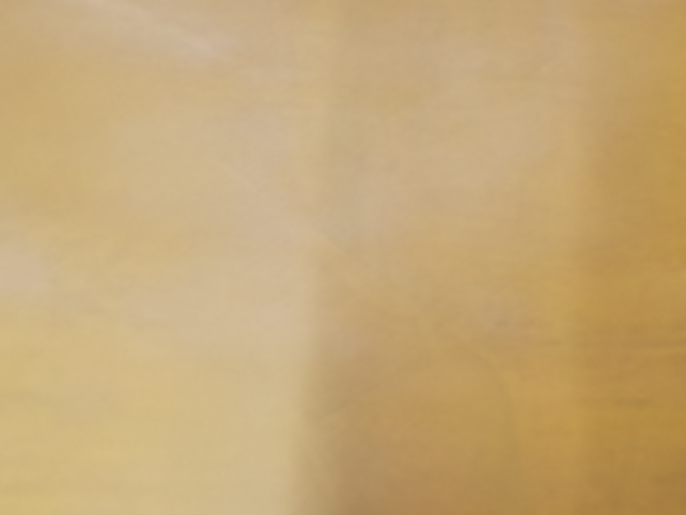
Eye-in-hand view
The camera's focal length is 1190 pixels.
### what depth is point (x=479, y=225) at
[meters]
That's 0.177 m.

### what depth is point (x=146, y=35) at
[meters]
That's 0.193 m.

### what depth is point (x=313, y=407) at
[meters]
That's 0.171 m.

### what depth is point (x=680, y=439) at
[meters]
That's 0.164 m.

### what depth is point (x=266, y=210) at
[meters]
That's 0.181 m.

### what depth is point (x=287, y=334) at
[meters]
That's 0.175 m.

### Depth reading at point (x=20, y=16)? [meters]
About 0.197 m.

